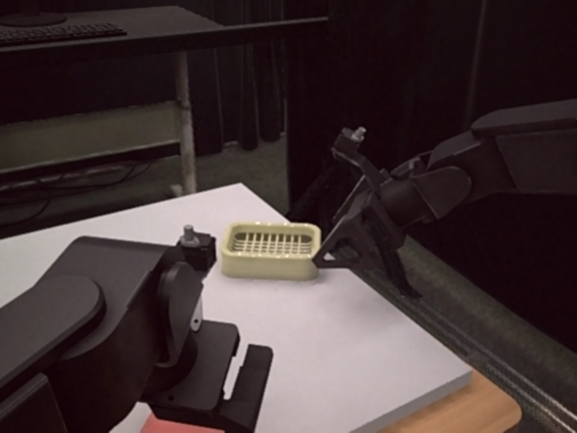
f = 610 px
- Which is farther away in this picture, the soap dish at pixel 253,264 or the point at 564,229?
- The farther one is the point at 564,229.
- I want to know how far the point at 41,301 is from the camera. I need it in meters.
- That's 0.29 m.
- Camera distance of the point at 424,252 (meters)?
- I'd estimate 2.05 m.
- For the point at 502,226 and the point at 380,125, whose distance to the camera is larger?
- My answer is the point at 380,125.
- whether the point at 396,70 is farther from the viewer than the point at 191,365
Answer yes or no.
- Yes
- Using depth, how far is the point at 380,125 from the soap dish at pixel 253,264 (meters)?
- Looks like 1.50 m.
